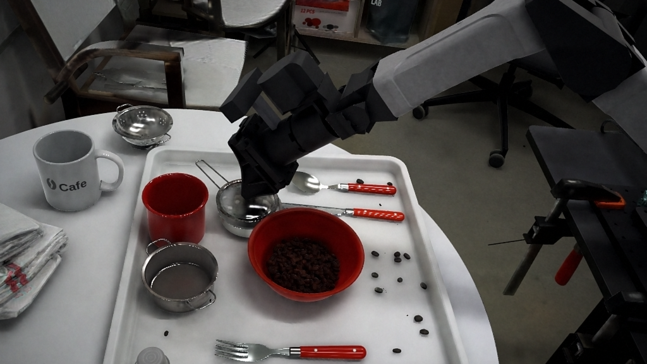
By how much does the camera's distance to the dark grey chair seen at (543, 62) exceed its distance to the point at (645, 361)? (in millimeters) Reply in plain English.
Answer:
The front-to-back separation from the point at (645, 361) back to the dark grey chair seen at (543, 62) is 1452 millimeters.
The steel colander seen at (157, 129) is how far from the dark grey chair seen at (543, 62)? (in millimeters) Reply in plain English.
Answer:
The vector from the dark grey chair seen at (543, 62) to the steel colander seen at (157, 129) has a length of 1611 millimeters.
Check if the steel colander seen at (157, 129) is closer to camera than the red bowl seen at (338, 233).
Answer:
No
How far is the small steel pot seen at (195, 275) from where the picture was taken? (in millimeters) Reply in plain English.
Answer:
The depth of the small steel pot seen at (195, 275) is 757 millimeters.
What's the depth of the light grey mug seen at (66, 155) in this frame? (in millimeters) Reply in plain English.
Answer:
The light grey mug seen at (66, 155) lies at roughly 837 millimeters from the camera.
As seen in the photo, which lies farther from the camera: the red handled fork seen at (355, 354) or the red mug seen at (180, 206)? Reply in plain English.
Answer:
Of the red handled fork seen at (355, 354) and the red mug seen at (180, 206), the more distant from the viewpoint is the red mug.
